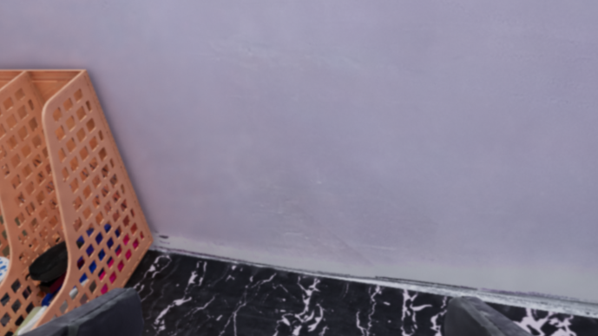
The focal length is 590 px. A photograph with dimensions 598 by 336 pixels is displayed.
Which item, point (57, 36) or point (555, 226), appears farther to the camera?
point (57, 36)

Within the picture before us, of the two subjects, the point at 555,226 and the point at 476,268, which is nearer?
the point at 555,226

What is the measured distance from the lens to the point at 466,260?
68.8 centimetres

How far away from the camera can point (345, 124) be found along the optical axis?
619 mm

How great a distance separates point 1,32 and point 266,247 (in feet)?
1.360

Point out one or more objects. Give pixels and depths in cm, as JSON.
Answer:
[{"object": "orange organizer tray", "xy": [54, 114], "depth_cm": 73.6}]

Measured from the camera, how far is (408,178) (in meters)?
0.638

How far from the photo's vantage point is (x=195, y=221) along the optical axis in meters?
0.794

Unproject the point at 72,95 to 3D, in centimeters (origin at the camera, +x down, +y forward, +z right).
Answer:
(-8.2, 66.2, -25.4)

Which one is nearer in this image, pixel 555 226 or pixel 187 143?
pixel 555 226

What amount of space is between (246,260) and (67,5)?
0.393 m

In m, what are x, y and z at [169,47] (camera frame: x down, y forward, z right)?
(-0.129, 0.629, -0.138)

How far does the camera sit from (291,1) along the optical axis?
553 mm

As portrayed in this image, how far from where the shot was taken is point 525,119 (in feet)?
1.819

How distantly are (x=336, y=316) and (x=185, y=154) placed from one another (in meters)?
0.267

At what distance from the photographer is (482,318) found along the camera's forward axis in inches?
4.69

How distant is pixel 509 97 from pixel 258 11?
0.253 meters

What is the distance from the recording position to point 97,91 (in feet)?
2.302
